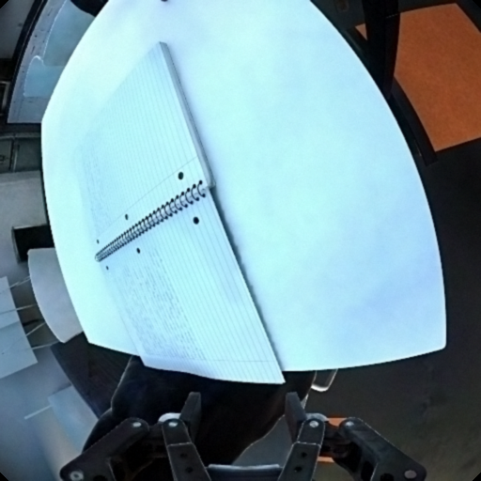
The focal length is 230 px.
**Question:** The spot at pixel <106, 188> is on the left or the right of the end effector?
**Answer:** left

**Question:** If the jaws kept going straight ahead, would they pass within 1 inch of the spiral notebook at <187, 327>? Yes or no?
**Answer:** No

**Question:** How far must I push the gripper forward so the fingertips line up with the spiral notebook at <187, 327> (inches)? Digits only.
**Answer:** 4.4

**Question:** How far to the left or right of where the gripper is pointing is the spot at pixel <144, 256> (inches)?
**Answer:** 4.7 to the left

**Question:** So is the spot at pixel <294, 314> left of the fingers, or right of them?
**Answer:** right

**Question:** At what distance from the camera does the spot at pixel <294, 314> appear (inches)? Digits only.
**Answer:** 7.2

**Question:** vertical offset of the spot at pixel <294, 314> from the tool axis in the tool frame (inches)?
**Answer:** 2.3 up

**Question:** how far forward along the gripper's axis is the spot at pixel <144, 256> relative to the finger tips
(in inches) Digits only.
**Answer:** 4.5

